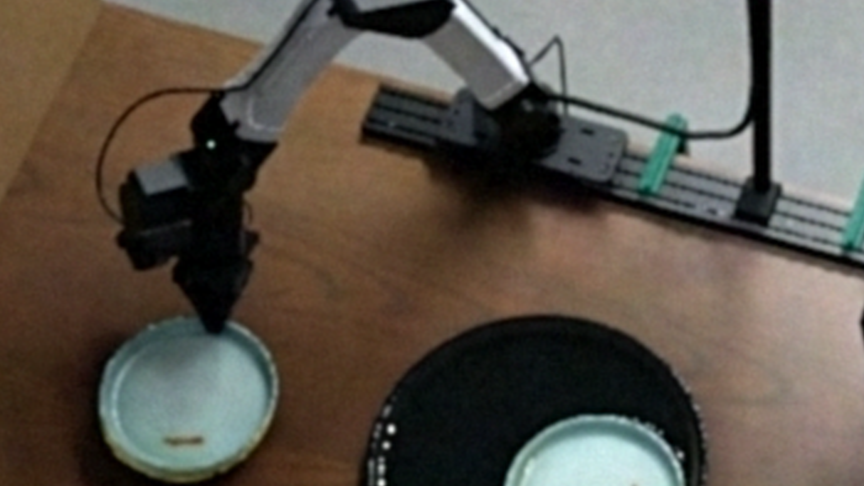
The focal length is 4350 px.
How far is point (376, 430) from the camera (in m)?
4.527
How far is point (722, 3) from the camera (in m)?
5.790
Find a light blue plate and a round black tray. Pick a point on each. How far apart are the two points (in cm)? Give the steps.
Light blue plate: at (601, 462), depth ~ 451.8 cm
Round black tray: at (472, 423), depth ~ 454.4 cm
Gap across the image ~ 14.0 cm
Depth gap = 454.4 - 451.8 = 2.6 cm
Total distance = sqrt(gap across the image**2 + depth gap**2) = sqrt(14.0**2 + 2.6**2) = 14.2 cm
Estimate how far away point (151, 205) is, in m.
4.450
